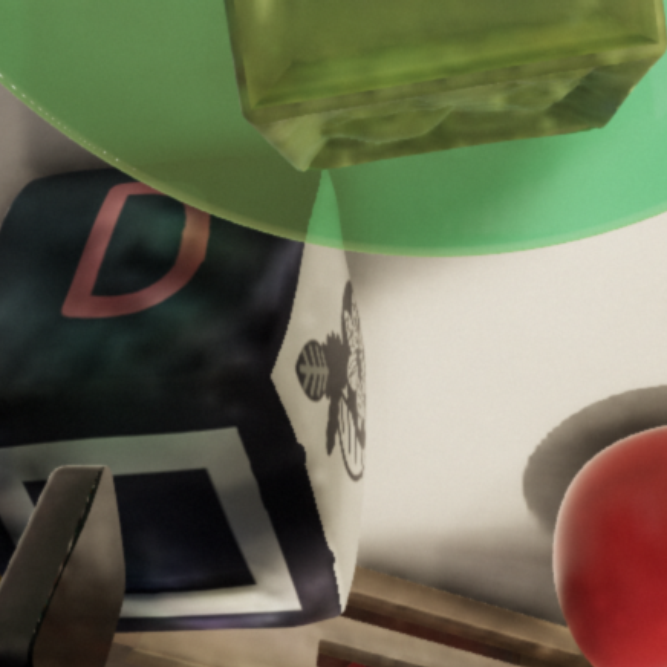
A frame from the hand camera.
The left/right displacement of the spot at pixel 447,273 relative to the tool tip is 1.3 centimeters to the right.
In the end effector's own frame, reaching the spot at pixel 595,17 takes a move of 2.4 centimeters to the right, 6.1 centimeters up and 1.4 centimeters forward.
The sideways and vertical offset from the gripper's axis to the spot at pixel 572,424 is 5.0 centimeters to the right and 8.0 centimeters down.
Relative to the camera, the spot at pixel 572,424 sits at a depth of 32.5 centimeters.
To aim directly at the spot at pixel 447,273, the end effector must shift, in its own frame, down.
